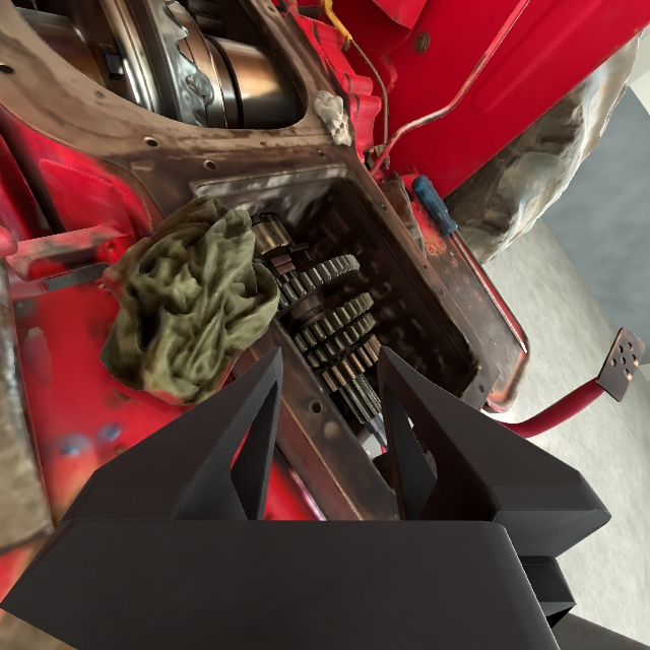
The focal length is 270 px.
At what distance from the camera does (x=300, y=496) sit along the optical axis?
238 millimetres

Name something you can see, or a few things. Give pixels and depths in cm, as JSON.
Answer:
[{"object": "perforated foot pedal", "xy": [538, 423], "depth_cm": 47.3}, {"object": "green rag", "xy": [187, 267], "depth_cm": 17.9}, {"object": "blue handled screwdriver", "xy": [429, 194], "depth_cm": 51.1}, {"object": "white rag", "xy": [327, 101], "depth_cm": 34.3}, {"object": "long red lever", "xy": [486, 54], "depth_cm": 35.0}]

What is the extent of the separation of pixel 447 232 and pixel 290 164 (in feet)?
1.14

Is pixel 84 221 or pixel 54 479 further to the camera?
pixel 84 221

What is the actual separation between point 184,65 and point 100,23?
77 mm

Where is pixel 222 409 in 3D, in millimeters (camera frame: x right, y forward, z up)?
(-25, 67, -21)

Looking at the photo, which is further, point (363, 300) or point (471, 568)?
point (363, 300)

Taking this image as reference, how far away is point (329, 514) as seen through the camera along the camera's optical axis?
0.792 ft

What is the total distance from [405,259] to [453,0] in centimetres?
46.9

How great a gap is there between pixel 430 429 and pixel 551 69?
2.041 ft

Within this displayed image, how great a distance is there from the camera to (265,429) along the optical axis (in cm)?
10.1

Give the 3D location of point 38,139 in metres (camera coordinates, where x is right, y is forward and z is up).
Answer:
(-0.201, 0.190, 0.130)

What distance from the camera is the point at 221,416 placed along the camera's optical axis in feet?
0.21

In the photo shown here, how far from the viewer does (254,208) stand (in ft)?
1.07

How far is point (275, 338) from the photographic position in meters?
0.22

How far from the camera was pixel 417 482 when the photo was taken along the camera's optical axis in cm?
9.1

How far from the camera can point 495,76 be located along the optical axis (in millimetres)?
454

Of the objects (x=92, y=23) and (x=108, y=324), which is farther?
(x=92, y=23)
